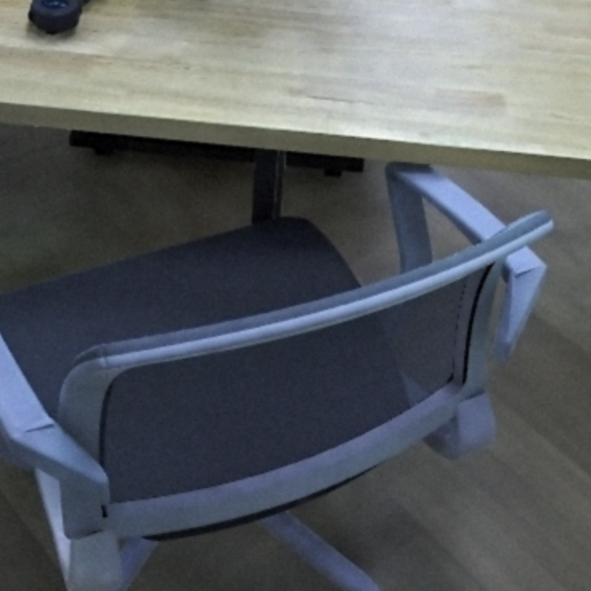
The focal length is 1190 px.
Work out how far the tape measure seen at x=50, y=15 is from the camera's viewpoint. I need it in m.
Roughly 1.46 meters.

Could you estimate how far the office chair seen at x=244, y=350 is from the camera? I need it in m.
Roughly 1.06 meters.

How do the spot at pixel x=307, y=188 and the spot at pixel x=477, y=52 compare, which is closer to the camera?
The spot at pixel x=477, y=52.

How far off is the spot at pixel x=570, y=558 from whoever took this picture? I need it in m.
Roughly 1.78 meters.

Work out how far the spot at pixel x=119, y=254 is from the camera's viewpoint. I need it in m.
Roughly 2.20 meters.

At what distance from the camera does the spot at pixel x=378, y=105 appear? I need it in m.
Roughly 1.42 meters.

